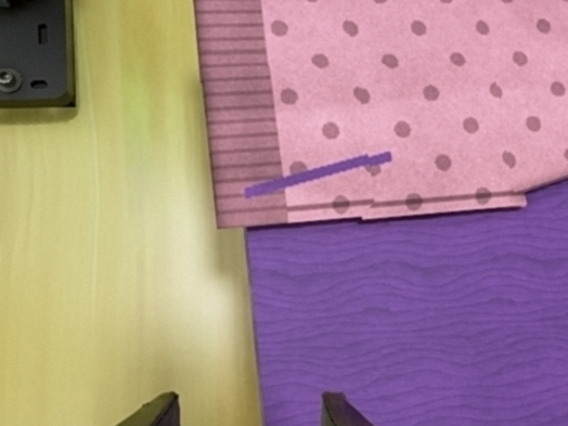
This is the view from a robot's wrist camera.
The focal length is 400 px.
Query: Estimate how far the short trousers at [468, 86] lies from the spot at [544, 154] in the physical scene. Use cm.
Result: 5.2 centimetres
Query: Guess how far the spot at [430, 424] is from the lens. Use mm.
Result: 175 millimetres
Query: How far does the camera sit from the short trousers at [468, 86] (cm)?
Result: 21.6 centimetres
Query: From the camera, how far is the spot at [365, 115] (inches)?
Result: 8.0 inches
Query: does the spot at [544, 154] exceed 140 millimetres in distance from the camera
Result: yes
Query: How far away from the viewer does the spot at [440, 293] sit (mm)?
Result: 193 millimetres
